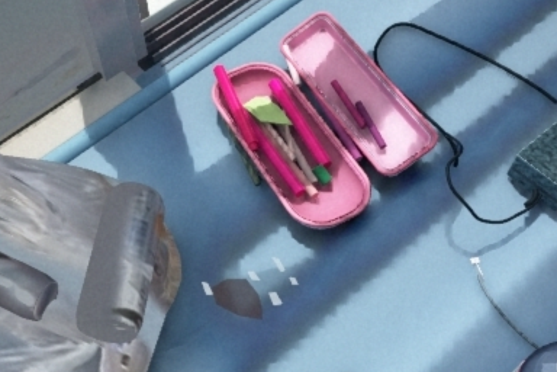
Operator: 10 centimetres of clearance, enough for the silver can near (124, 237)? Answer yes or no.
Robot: Yes
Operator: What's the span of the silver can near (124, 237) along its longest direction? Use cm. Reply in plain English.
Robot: End to end, the silver can near (124, 237) spans about 14.9 centimetres.
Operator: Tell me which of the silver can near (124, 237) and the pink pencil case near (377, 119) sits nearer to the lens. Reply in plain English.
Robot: Of the silver can near (124, 237) and the pink pencil case near (377, 119), the camera is closer to the silver can.
